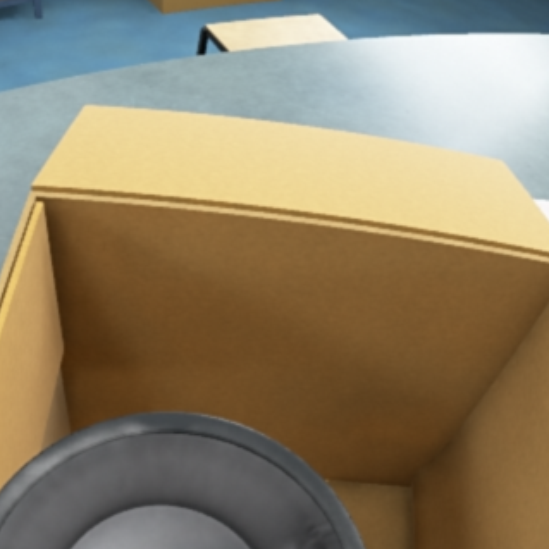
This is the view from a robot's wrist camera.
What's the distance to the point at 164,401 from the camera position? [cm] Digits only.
39.6
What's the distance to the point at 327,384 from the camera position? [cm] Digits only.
37.8
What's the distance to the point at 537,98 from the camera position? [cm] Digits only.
93.3
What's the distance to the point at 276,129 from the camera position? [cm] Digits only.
37.0
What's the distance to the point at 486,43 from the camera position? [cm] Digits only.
103.0
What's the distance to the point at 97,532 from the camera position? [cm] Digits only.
8.6
